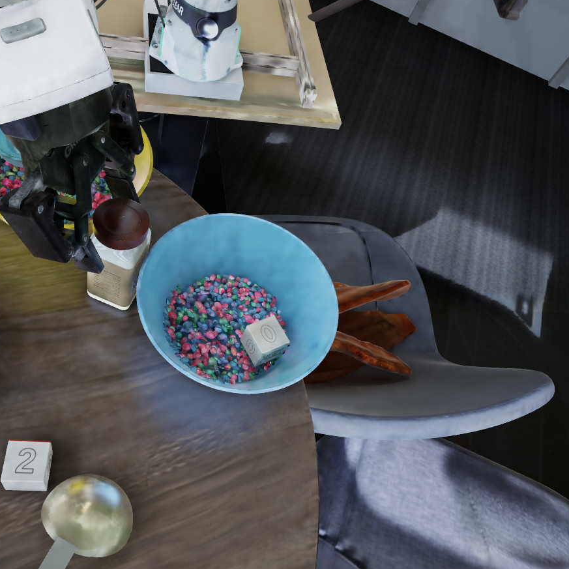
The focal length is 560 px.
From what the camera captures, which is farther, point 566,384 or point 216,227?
point 566,384

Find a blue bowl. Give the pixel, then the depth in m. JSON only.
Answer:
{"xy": [258, 241], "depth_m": 0.541}

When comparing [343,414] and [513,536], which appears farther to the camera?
[513,536]

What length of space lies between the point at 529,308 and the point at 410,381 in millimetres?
1176

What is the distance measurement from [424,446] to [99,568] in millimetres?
981

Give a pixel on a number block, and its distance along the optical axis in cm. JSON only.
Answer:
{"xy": [26, 463], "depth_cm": 39.9}

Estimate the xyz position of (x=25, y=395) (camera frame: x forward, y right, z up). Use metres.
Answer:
(0.451, -0.213, -0.090)

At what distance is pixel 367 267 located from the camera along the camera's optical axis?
1489 millimetres

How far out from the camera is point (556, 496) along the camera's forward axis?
51.65 inches

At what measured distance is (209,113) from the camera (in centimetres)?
111.3

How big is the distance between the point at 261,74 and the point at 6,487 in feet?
3.316

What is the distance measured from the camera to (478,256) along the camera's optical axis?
7.152 ft

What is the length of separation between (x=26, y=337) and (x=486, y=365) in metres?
1.713

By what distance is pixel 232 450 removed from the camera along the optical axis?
479 millimetres

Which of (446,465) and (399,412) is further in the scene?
(446,465)

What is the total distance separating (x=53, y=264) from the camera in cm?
51.9

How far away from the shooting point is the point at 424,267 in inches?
81.49

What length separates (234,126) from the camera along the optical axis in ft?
7.106

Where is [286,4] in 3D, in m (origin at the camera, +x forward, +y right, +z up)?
(1.283, 0.004, 0.644)
